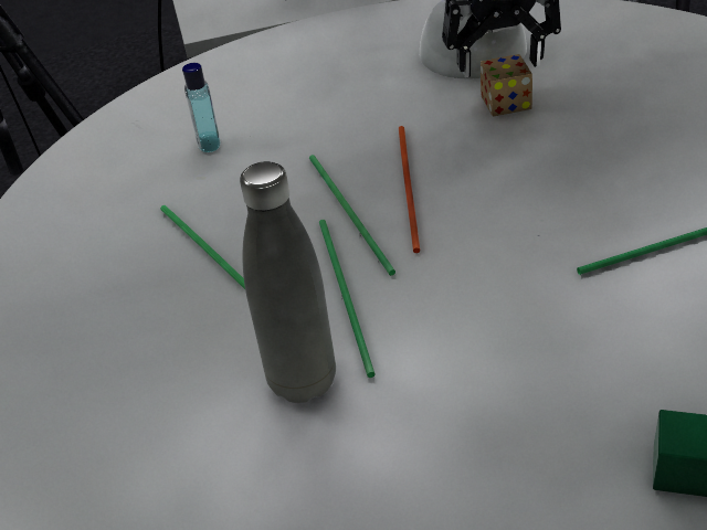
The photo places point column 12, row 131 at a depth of 2.79 metres.
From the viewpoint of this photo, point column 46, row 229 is 1.20 metres away.
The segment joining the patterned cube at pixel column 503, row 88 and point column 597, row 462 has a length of 0.57 metres.
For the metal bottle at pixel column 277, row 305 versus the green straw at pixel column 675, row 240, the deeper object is the green straw.
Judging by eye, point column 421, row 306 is 1.03 metres from the camera.
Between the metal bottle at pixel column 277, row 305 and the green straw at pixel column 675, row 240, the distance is 0.47 metres.
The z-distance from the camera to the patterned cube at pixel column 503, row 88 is 1.26 metres.
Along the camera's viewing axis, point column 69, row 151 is 1.32 metres out.
